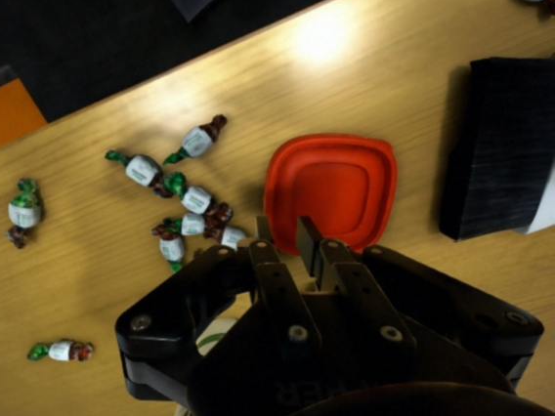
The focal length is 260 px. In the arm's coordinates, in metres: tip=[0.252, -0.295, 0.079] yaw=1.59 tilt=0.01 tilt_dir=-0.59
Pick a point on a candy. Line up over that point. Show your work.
Candy: at (141, 172)
Spot straight below the gripper: (270, 199)
Error right in the picture ≈ -0.107 m
Error up in the picture ≈ 0.023 m
Picture right, in the arm's axes = (cos(yaw), sin(yaw)) = (cos(1.59), sin(1.59)) = (-0.019, 1.000)
Picture up, in the arm's axes = (-sin(yaw), cos(yaw)) = (-1.000, -0.019)
Move = error right · picture right + error up · picture up = -0.107 · (-0.019, 1.000) + 0.023 · (-1.000, -0.019) = (-0.021, -0.107) m
New position = tip + move = (0.252, -0.295) + (-0.021, -0.107) = (0.231, -0.402) m
Distance to move = √((-0.021)² + (-0.107)²) = 0.109 m
Lined up before the move (within 0.02 m)? 0.109 ≥ 0.02, so no
